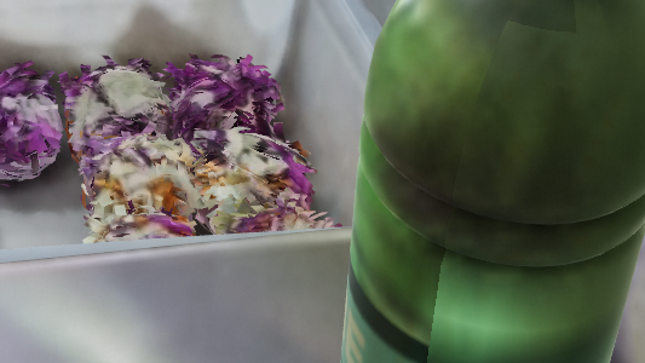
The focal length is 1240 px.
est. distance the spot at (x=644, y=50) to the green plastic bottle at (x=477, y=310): 0.08 meters
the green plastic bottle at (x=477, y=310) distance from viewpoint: 0.31 meters
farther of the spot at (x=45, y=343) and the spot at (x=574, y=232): The spot at (x=45, y=343)
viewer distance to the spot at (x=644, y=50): 0.28 meters
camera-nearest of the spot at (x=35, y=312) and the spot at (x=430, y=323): The spot at (x=430, y=323)
